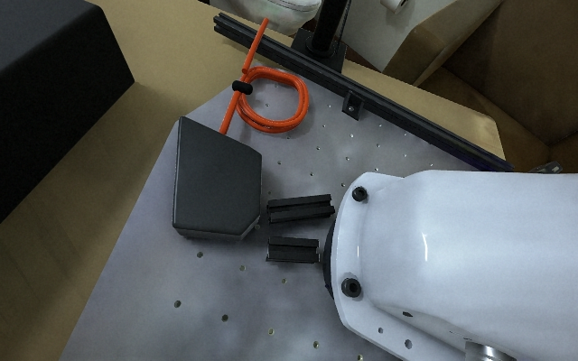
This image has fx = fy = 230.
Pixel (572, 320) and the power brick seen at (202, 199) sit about 22.9 centimetres from each other.
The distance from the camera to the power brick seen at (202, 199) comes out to 19.6 centimetres.
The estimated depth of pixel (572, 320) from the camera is 10.4 centimetres.
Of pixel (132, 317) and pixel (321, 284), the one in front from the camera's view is pixel (132, 317).
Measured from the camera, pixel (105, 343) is 16.4 centimetres away.
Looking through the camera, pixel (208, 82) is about 31.2 centimetres away.
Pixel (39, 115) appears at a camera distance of 19.0 centimetres.
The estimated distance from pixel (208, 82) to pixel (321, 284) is 29.0 centimetres.
